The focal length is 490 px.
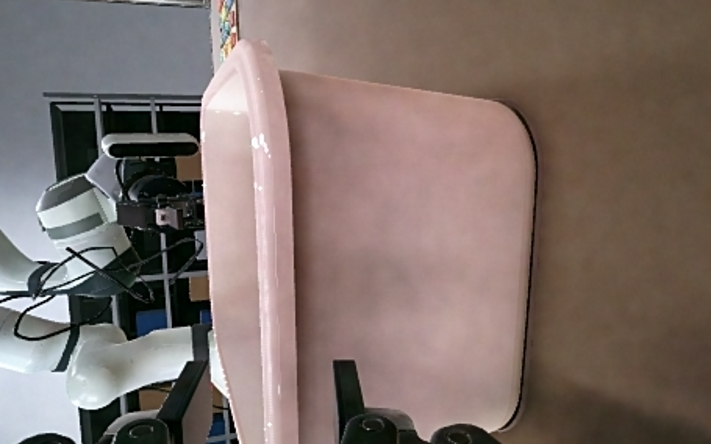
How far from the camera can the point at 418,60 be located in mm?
353

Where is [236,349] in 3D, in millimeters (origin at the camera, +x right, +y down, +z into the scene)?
(-109, 116, 430)

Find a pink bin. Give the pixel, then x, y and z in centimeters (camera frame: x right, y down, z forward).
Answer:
[302, 169], at (-2.1, -2.0, 18.9)

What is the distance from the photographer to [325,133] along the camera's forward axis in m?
0.195

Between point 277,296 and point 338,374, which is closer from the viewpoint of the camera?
point 338,374

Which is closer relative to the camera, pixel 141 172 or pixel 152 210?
pixel 152 210

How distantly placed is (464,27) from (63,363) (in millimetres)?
1040

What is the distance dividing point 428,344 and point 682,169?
4.70 inches

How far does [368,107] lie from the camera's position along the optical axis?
0.211 m

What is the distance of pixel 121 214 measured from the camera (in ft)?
1.798

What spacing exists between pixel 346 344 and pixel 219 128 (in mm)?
297

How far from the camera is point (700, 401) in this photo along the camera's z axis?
0.584 ft

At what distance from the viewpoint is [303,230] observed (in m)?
0.191

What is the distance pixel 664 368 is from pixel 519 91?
14.3 centimetres

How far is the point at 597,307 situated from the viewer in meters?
0.218

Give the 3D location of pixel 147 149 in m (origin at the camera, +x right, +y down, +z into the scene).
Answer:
(-0.269, -0.093, 0.614)

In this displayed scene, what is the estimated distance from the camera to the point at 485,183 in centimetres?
23.0

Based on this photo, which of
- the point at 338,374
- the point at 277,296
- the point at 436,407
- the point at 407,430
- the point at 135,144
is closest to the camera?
the point at 407,430
